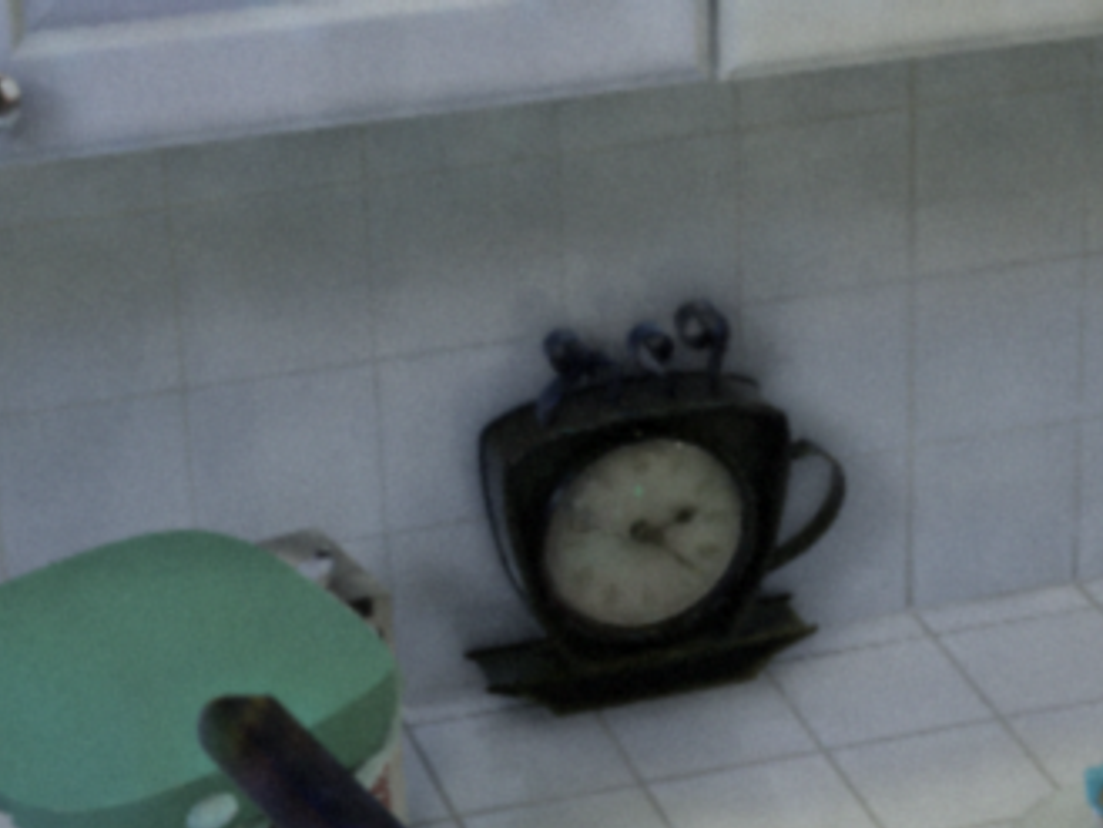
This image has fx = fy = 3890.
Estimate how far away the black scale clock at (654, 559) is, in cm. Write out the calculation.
Physical span ≈ 22.3 cm
Edges: (644, 700), (671, 342)
Apparent span = √((671 − 644)² + (700 − 342)²) = 359 px
Distance from the camera = focal length × physical span / apparent span = 3890 × 22.3 / 359 = 241.6 cm
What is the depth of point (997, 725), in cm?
231.1
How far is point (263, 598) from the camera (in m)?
1.961
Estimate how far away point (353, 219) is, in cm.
218.6
